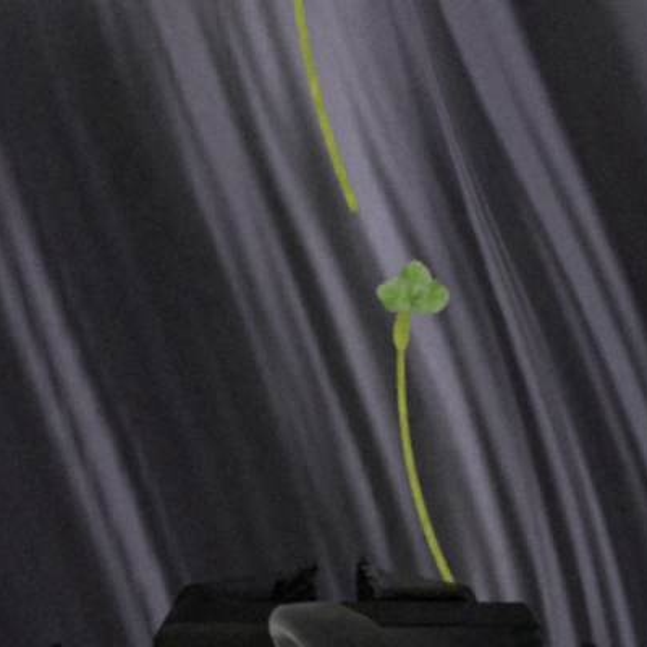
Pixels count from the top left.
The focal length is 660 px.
the small plant at (414, 277) distance (gripper tips): 13.0 cm
the surface at (329, 125) sideways distance from gripper: left 0.6 cm
finger alignment to the surface at (431, 295): right 3.7 cm, up 8.8 cm
Tool tip up/down in camera frame to the surface at (329, 125): up
side offset from the fingertips to the surface at (424, 521): right 3.6 cm
